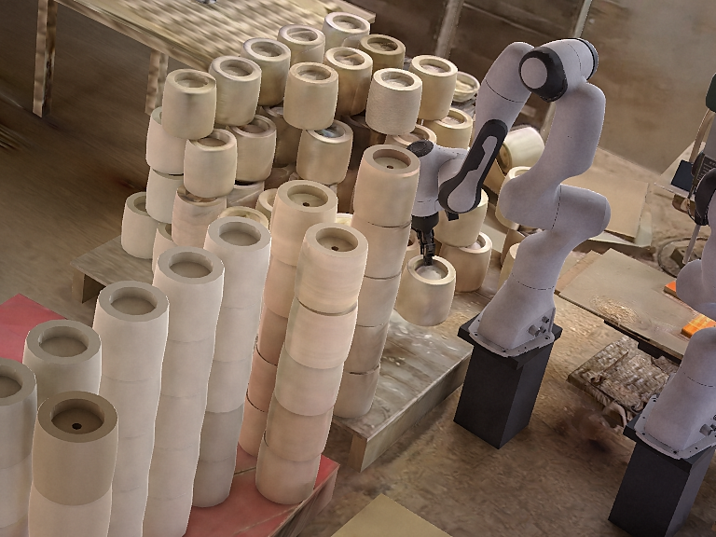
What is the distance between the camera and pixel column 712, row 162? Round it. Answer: roughly 11 ft
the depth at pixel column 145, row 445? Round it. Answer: roughly 9 ft
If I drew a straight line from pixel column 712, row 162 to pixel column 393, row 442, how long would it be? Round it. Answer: roughly 3 ft
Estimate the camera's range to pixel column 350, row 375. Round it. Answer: roughly 11 ft
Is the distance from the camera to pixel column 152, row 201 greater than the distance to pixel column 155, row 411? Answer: yes
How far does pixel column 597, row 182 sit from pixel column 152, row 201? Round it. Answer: roughly 6 ft
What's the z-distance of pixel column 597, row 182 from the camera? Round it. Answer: roughly 15 ft
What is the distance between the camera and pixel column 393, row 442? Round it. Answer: roughly 11 ft
